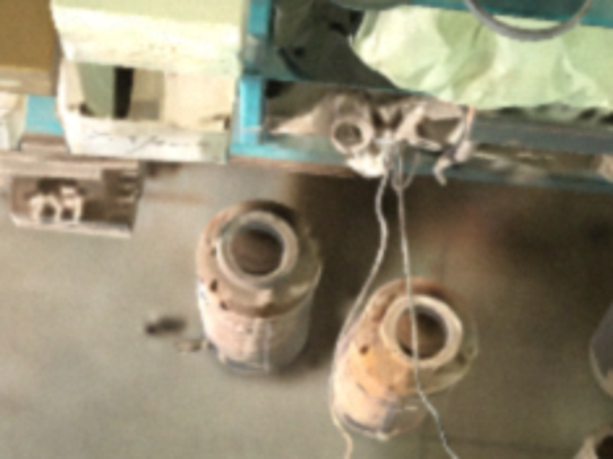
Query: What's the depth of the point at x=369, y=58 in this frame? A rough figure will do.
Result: 11 feet
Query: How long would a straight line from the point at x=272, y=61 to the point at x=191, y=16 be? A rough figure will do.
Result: 2 feet
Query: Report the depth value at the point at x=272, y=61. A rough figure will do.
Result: 12 feet
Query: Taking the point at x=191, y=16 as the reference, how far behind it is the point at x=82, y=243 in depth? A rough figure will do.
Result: 4 feet
